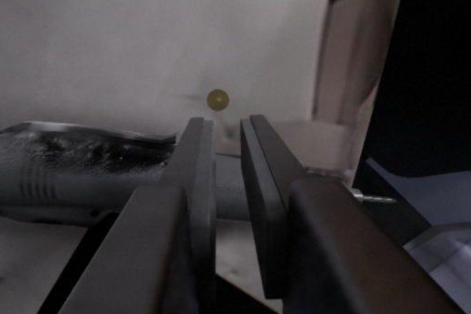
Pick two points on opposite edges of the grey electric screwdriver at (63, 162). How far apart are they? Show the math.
Actual size ≈ 5.1 cm
Opposite edges: (58, 224), (67, 123)
Size in pixels = √((67 - 58)² + (224 - 123)²) = 101 px
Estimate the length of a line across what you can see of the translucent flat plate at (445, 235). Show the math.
Actual size ≈ 7.8 cm
Opposite edges: (437, 224), (457, 251)
Size in pixels = √((457 - 437)² + (251 - 224)²) = 34 px
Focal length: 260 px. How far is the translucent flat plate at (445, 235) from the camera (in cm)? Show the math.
Depth = focal length · actual size / size in pixels = 260 · 7.8 / 34 = 59.6 cm
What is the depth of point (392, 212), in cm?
73.0
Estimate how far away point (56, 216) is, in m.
0.13
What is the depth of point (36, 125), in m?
0.13
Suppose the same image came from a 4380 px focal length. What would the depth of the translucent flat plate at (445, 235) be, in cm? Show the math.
Depth = focal length · actual size / size in pixels = 4380 · 7.8 / 34 = 1004.8 cm
